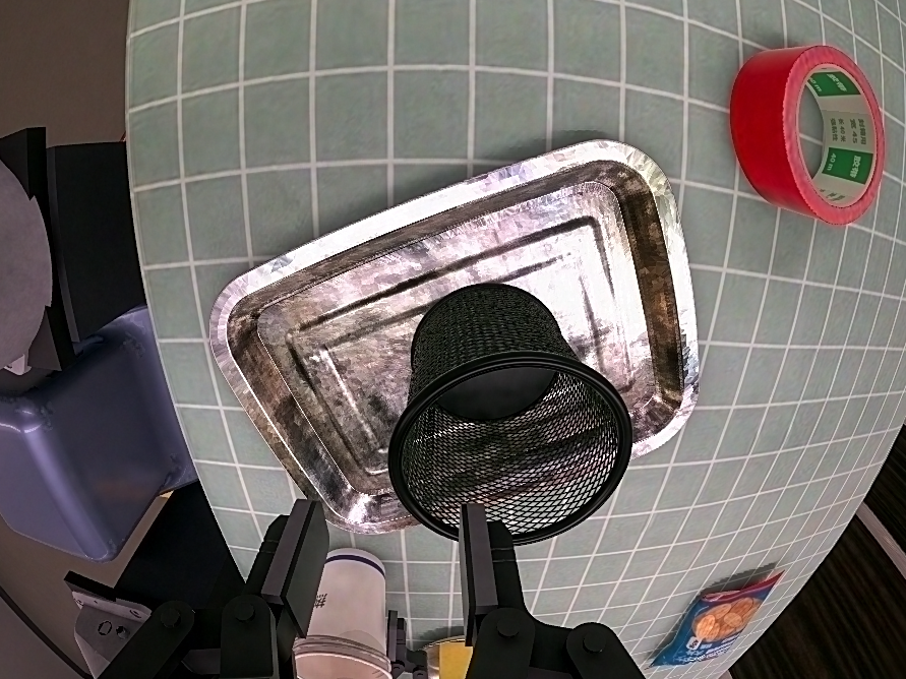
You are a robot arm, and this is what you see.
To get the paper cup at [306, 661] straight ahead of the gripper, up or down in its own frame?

In the tool frame, the vertical direction toward the paper cup at [306, 661] is down.

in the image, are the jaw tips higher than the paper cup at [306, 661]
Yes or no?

Yes.

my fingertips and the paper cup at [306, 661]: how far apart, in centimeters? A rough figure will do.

Measured from the fingertips, the paper cup at [306, 661] is 23 cm away.

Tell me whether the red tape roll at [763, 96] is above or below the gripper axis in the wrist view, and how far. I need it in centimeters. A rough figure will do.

From the hand camera's perspective, the red tape roll is offset from the gripper centerline by 16 cm up.

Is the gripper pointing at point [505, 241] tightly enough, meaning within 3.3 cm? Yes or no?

no

